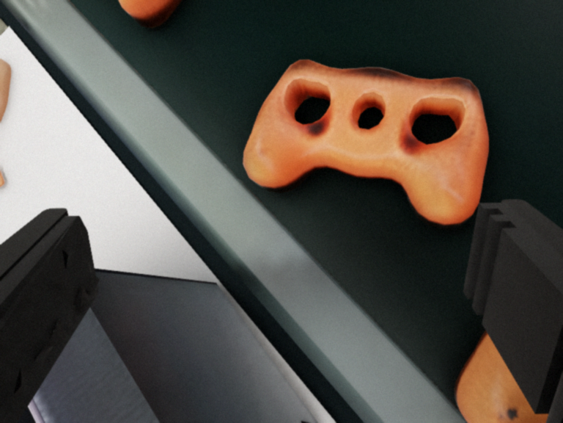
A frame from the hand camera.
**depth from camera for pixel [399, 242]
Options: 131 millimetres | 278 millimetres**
278 millimetres

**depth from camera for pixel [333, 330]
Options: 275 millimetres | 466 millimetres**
275 millimetres

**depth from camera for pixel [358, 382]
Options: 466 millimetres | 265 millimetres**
265 millimetres

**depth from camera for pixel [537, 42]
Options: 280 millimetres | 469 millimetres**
280 millimetres

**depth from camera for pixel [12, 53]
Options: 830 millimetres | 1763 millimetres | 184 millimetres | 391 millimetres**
391 millimetres

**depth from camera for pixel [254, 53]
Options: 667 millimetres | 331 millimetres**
331 millimetres

